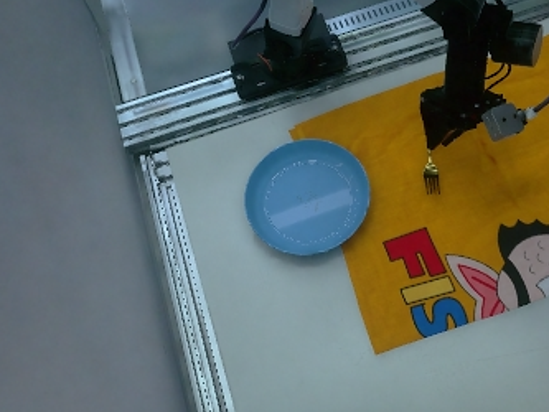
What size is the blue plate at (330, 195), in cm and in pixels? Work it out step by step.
Physical size: about 19.7 cm
Opposite edges: (263, 240), (350, 153)
Size in the image = sqrt((350 - 263)^2 + (240 - 153)^2) = 123 px
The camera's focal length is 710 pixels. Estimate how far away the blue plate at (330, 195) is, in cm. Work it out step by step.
Depth = focal length * physical size / size in the image = 710 * 19.7 / 123 = 113.7 cm
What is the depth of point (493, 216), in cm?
109.0
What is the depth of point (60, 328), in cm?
64.9
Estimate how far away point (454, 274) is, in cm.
105.6
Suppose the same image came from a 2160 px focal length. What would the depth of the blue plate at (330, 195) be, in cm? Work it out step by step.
Depth = focal length * physical size / size in the image = 2160 * 19.7 / 123 = 346.0 cm
